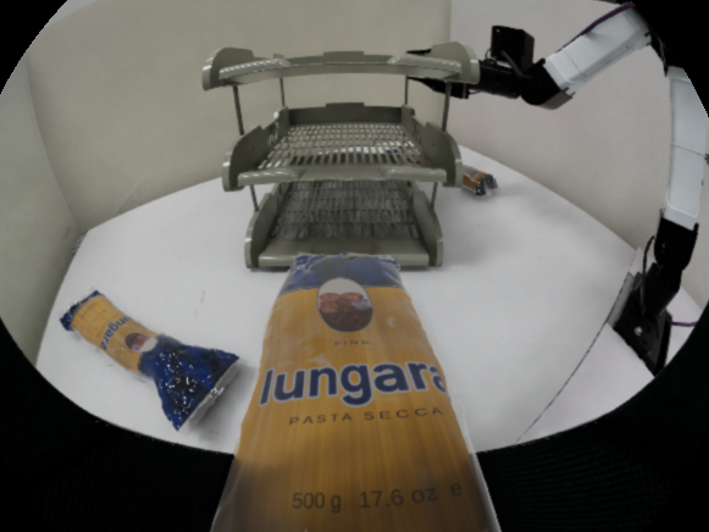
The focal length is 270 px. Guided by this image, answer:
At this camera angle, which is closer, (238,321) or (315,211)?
(238,321)

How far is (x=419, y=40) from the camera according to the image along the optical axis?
610mm

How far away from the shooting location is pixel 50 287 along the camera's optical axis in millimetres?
291

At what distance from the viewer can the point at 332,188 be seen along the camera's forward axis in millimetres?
489

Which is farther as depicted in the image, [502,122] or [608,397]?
[502,122]

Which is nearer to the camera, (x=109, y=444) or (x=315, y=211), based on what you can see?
(x=109, y=444)

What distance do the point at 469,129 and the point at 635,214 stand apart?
0.575 m

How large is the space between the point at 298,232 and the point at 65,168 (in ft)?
2.087

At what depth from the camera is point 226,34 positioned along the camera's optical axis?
0.398 m

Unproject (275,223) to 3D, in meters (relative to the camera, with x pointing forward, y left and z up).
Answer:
(0.398, 0.121, 0.065)

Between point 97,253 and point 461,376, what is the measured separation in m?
0.640

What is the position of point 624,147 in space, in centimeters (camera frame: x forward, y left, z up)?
(34.6, -60.8, 27.2)

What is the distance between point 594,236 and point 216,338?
0.679 m

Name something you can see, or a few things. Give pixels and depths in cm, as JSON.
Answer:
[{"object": "pasta bag", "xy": [161, 365], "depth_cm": 17.4}]

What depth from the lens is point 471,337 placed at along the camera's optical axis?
249mm

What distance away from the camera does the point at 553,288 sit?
297mm

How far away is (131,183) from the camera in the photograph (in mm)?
479

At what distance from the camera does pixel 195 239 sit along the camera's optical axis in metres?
0.379
